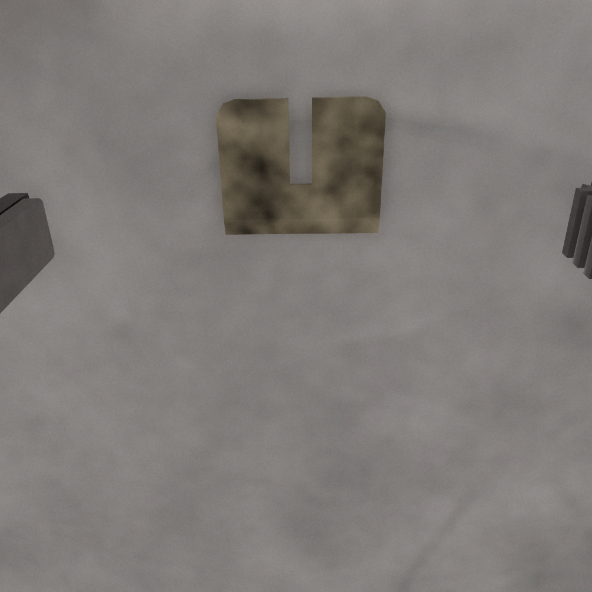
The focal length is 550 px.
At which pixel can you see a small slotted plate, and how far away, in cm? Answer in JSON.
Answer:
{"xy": [278, 209], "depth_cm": 15.2}

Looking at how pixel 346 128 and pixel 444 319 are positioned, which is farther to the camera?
pixel 444 319

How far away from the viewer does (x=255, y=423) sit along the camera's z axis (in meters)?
0.193

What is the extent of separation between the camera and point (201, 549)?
0.742 feet

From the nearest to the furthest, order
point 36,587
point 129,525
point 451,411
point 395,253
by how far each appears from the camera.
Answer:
point 395,253, point 451,411, point 129,525, point 36,587

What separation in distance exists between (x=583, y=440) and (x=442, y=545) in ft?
0.228

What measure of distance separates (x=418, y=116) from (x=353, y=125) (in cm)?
1.7

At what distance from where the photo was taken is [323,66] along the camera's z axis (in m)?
0.135

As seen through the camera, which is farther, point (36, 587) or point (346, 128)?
point (36, 587)

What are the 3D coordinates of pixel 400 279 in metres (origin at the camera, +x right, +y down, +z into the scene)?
(0.031, -0.005, 0.165)

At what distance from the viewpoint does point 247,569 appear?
23.2 centimetres

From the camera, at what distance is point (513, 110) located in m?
0.140

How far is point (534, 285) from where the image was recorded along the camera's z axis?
0.542ft

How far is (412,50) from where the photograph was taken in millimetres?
133

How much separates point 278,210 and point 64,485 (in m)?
0.140

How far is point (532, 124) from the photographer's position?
5.57 inches

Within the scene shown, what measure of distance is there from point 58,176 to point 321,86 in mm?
77

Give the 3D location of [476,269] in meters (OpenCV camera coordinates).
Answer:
(0.053, -0.008, 0.163)
